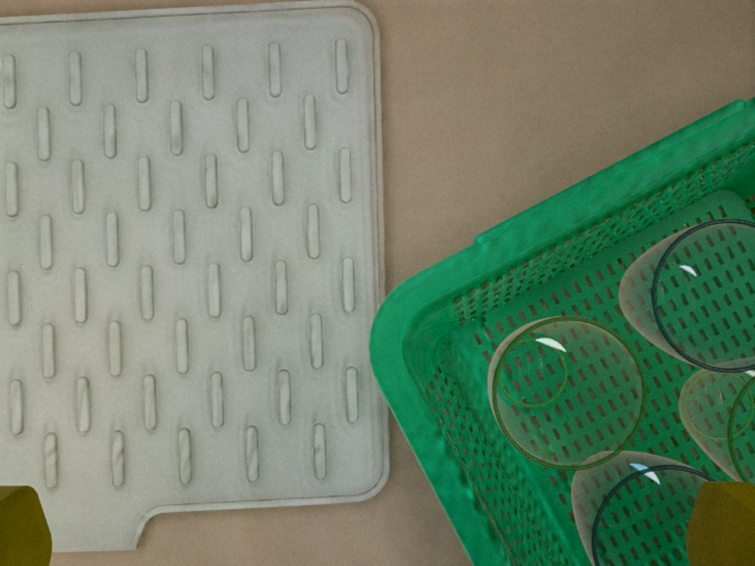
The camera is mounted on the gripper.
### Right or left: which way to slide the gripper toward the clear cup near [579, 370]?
Right.

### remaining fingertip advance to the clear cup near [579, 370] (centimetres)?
24.2 centimetres.

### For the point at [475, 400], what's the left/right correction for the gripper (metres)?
0.060 metres to the right.

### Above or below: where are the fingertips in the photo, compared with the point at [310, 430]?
Below.

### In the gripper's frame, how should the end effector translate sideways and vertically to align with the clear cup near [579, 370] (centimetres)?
11.7 centimetres to the right and 14.1 centimetres down.

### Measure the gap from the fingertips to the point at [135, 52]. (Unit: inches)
14.9 inches.

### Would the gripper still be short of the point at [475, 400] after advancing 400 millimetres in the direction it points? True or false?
False.

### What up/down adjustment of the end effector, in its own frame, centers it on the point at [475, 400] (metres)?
0.166 metres down.

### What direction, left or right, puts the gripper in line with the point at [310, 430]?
Left.

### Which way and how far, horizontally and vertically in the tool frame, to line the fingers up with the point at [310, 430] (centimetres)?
4.0 centimetres to the left and 18.5 centimetres down.

